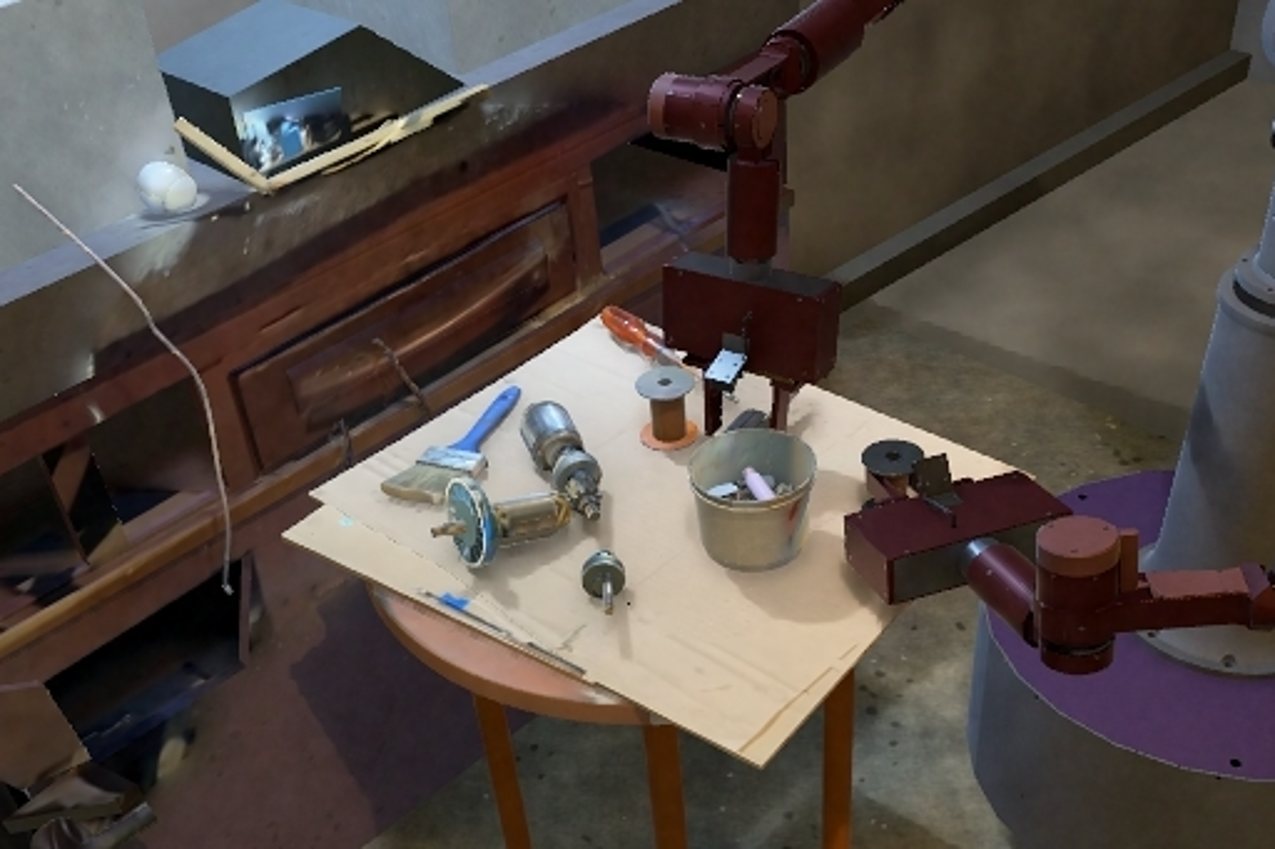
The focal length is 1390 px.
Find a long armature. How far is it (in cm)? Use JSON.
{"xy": [554, 431], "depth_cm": 135.5}
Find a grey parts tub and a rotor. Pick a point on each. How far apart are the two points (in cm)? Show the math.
Grey parts tub: at (770, 541), depth ≈ 120.7 cm
Rotor: at (519, 516), depth ≈ 127.0 cm
Offset across the image ≈ 22.2 cm
Depth offset = 127.0 - 120.7 = 6.3 cm
Straight-line distance = sqrt(offset across the image^2 + depth offset^2) = sqrt(22.2^2 + 6.3^2) = 23.1 cm
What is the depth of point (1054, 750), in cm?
158.6
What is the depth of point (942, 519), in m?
1.133
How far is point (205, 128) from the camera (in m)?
1.392
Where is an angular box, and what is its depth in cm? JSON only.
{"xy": [257, 63], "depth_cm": 136.6}
